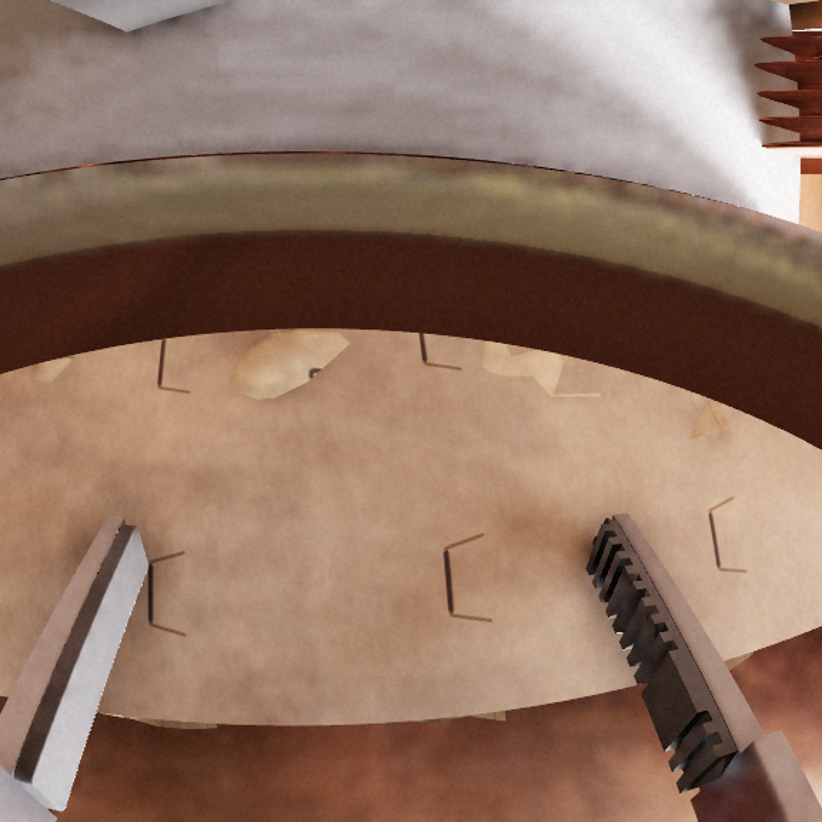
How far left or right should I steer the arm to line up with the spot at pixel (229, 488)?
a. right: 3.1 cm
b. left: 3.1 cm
b

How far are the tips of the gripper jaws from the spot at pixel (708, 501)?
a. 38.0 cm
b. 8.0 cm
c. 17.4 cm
b

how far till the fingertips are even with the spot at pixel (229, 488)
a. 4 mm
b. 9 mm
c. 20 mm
c

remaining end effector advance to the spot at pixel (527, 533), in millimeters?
8 mm.

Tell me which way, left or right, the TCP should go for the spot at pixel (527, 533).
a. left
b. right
b

